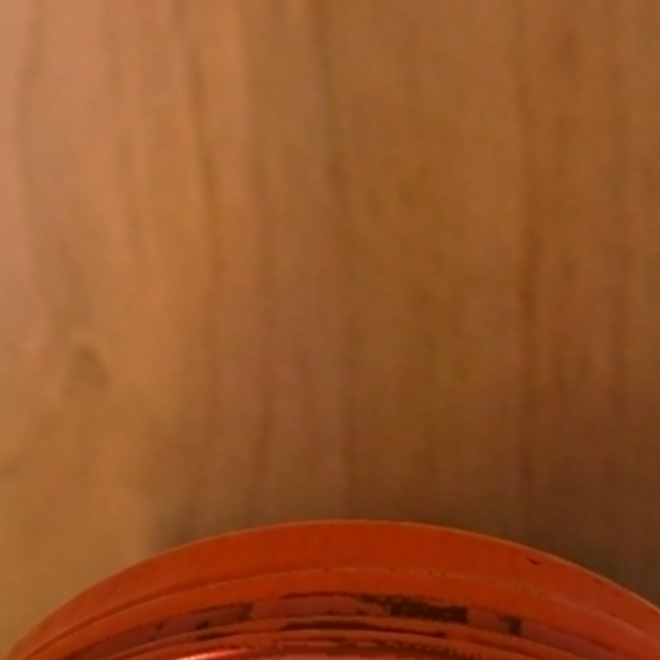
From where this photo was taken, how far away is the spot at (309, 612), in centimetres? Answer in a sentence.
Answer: The depth of the spot at (309, 612) is 7.2 cm.
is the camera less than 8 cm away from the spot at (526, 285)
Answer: No.
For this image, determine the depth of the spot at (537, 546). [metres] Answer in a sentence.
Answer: Seen from the camera, the spot at (537, 546) lies at a depth of 0.120 m.
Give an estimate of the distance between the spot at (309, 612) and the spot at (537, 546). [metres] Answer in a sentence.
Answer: A straight line from the spot at (309, 612) to the spot at (537, 546) would be 0.052 m long.
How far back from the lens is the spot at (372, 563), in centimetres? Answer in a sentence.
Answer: The distance between the lens and the spot at (372, 563) is 7.6 cm.
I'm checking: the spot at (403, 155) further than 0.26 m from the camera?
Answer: No.
